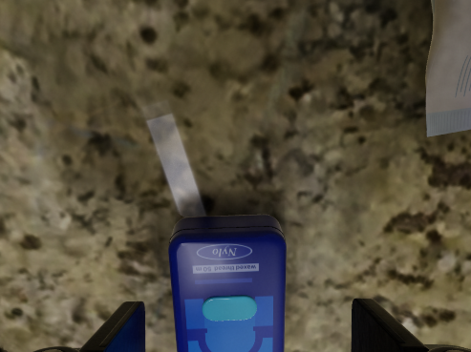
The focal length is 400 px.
**How big a vertical shift, in the gripper frame, aims the gripper at the spot at pixel 281,41 (inches)? Answer in a sentence.**
Measured in the wrist cam image, the spot at pixel 281,41's vertical distance from the end effector's aim line is 4 inches up.

**For the hand to aim right at the spot at pixel 423,217, up or down according to its camera? Answer in a sentence.**
In the wrist camera frame, the gripper points at the spot at pixel 423,217 by going up.

**Depth estimate for the blue dental floss box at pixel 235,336, please. Use inches. Answer in a sentence.**
The distance from the camera to the blue dental floss box is 5 inches.

**Gripper needs to go left or right to reach the spot at pixel 281,41? Answer in a sentence.**
From the hand's current position, the spot at pixel 281,41 is to the right.

**Tell me if the tool tip is pointed at the blue dental floss box with no more than 0.82 inches of miss. Yes or no?**
Yes.

